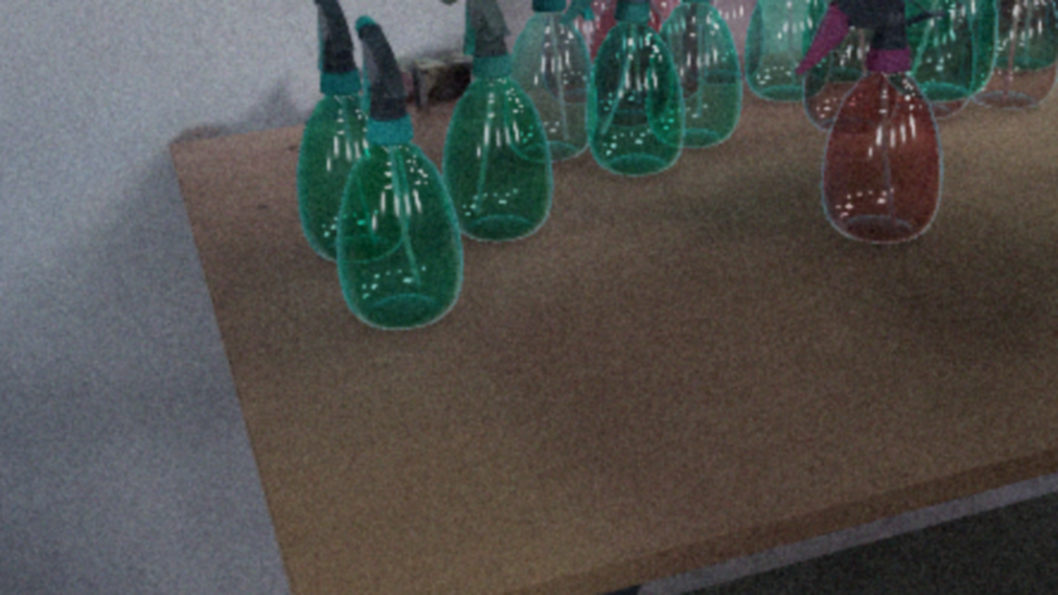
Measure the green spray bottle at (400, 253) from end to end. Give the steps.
Physical span ≈ 12.4 cm
Edges: (400, 143), (400, 329)
Span in the image = 329 - 143 = 186 px
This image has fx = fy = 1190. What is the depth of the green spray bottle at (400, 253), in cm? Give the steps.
Depth = focal length × physical span / span in the image = 1190 × 12.4 / 186 = 79.3 cm
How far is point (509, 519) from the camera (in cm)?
60.6
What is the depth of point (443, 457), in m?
0.661
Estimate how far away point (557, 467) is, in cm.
64.6
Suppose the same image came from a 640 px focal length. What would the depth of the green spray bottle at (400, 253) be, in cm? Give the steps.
Depth = focal length × physical span / span in the image = 640 × 12.4 / 186 = 42.7 cm
